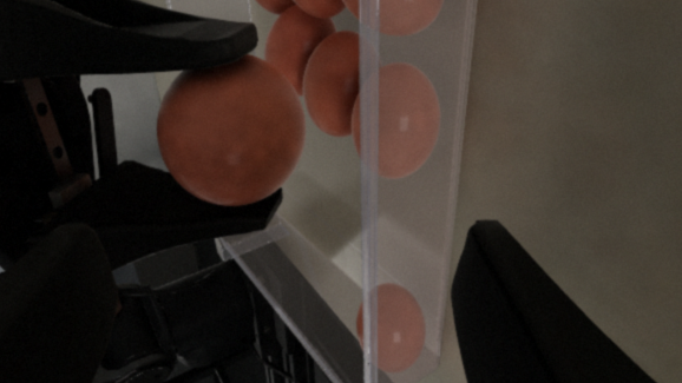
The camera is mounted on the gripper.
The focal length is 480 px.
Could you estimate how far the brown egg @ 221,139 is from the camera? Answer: 0.113 metres
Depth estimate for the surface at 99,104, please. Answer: 0.175 metres
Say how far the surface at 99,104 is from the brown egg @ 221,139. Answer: 0.090 metres
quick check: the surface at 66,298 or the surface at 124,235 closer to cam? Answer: the surface at 66,298
